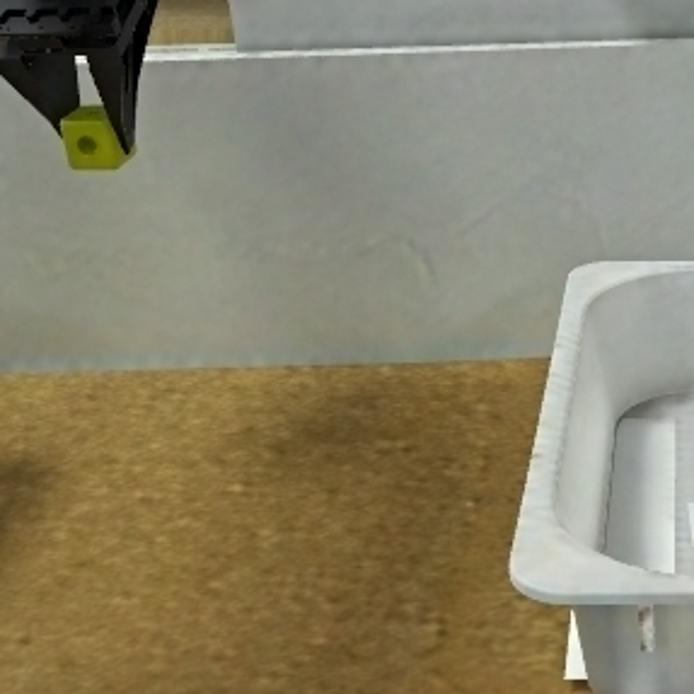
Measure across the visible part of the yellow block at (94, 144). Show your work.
Physical span ~ 4.3 cm
Edge pixels: (69, 113), (114, 169)
Span in the image = sqrt((114 - 69)**2 + (169 - 113)**2) = 72 px
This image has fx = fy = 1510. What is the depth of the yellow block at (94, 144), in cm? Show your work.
Distance from the camera = focal length * physical span / span in the image = 1510 * 4.3 / 72 = 90.2 cm
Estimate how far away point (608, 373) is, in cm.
101.7
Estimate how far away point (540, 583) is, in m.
0.683
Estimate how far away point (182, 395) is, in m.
1.128
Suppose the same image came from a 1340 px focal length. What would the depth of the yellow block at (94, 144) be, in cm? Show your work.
Distance from the camera = focal length * physical span / span in the image = 1340 * 4.3 / 72 = 80.0 cm
